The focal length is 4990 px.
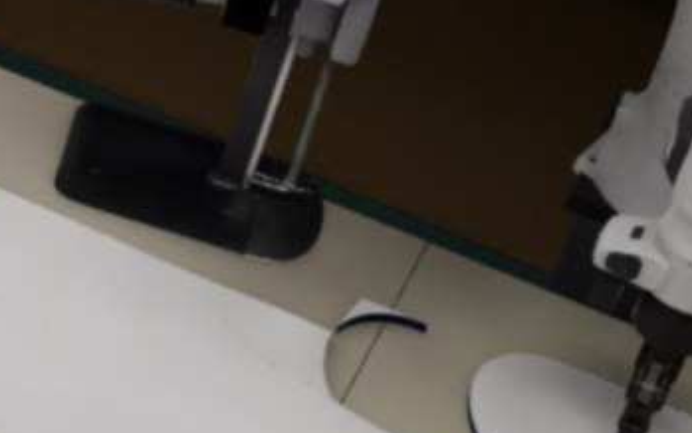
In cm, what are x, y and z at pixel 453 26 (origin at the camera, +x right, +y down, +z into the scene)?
(13.4, -23.6, 622.1)

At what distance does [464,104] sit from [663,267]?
6.055ft

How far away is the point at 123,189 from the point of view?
175.51 inches

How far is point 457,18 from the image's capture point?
20.473 feet

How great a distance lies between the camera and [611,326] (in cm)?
453.5

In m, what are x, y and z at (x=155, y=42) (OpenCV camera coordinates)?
(-0.228, -0.208, 5.978)

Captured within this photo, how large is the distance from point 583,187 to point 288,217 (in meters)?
0.333

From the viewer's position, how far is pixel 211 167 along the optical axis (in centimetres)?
452.9

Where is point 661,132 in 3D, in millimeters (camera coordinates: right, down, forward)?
(293, -78, 4634)

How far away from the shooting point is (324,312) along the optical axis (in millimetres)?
4414

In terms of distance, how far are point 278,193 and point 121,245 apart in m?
0.201

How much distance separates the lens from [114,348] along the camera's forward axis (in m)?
4.255

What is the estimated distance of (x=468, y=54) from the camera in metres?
6.175

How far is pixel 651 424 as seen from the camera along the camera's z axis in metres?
4.408

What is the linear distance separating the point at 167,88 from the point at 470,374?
1.559 m

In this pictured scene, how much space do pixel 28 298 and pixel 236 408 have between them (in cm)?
20.6

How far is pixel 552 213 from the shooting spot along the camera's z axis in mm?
5921
